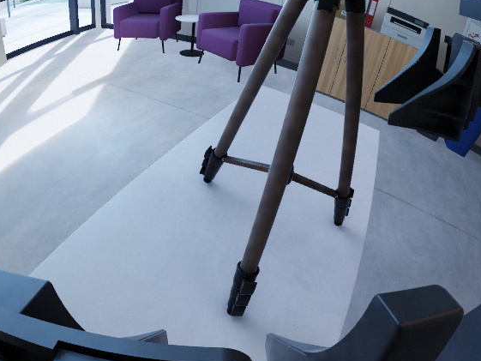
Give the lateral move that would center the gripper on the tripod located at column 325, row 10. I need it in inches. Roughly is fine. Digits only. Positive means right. +3
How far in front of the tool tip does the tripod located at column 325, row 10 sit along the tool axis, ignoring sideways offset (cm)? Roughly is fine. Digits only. 10
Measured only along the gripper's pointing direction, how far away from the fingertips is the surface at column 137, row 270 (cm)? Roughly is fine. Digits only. 20
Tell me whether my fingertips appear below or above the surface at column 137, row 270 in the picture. below
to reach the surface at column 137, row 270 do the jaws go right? no
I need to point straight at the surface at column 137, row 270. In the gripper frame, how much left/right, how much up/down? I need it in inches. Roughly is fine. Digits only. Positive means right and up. (-5, -4)
